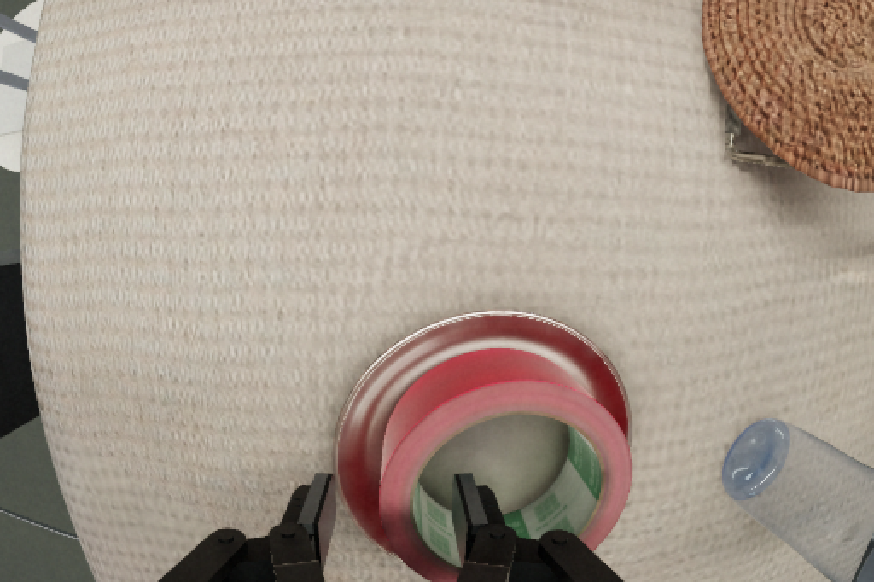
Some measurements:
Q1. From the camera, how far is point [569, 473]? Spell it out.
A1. Twenty centimetres.

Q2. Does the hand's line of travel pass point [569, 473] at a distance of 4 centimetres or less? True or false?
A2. False.

